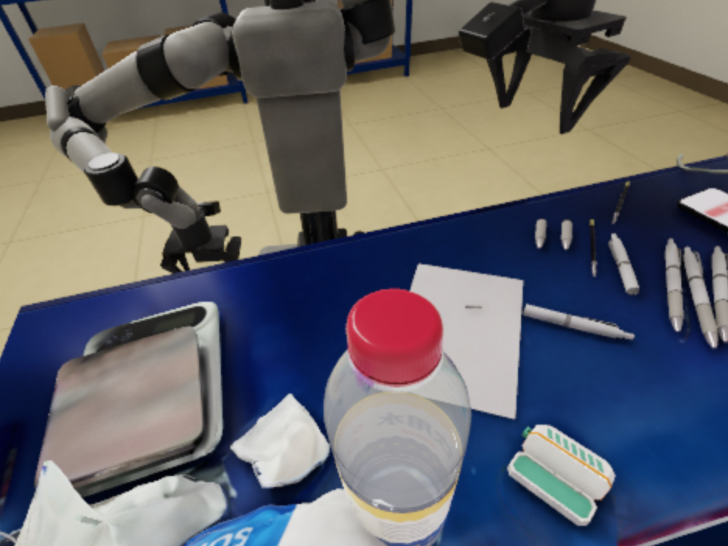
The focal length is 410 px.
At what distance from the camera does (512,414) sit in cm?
34.0

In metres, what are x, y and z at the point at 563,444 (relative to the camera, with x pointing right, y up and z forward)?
(0.146, -0.126, 0.300)

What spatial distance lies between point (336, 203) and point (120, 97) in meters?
0.476

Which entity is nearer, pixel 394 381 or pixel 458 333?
pixel 394 381

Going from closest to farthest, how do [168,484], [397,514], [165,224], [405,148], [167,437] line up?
1. [397,514]
2. [168,484]
3. [167,437]
4. [165,224]
5. [405,148]

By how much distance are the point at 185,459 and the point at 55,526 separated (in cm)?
10.0

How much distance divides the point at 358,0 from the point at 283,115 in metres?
0.239

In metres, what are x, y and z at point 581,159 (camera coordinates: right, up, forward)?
(1.081, 0.554, 2.193)

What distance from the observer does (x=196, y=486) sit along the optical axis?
292mm

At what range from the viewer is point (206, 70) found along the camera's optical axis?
719 mm

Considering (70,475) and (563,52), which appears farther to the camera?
(563,52)

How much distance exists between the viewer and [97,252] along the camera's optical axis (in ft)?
5.752

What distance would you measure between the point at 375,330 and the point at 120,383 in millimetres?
317

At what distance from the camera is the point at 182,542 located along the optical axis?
26.0cm

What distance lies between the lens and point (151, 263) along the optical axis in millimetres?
1685

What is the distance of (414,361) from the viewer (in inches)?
4.96

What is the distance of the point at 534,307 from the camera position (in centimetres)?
41.9

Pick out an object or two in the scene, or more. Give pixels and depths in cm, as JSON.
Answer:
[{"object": "crumpled white tissue", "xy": [287, 427], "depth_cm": 32.2}, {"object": "clear water bottle", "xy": [405, 442], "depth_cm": 14.3}, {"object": "grey digital weighing scale", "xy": [94, 431], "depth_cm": 31.3}]
